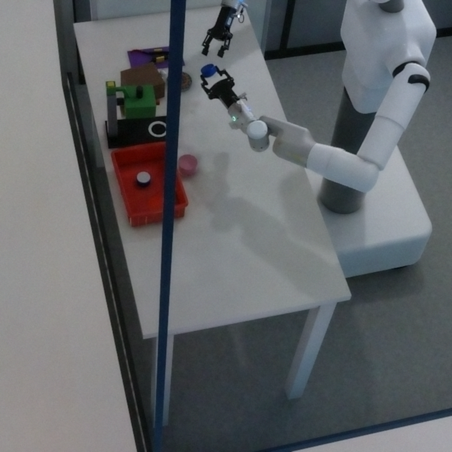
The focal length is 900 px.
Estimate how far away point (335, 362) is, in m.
3.26
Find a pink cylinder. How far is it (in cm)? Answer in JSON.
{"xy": [186, 162], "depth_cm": 272.9}
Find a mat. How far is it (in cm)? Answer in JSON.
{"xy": [142, 57], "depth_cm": 299.5}
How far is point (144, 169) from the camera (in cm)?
274.2
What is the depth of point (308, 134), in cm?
250.9
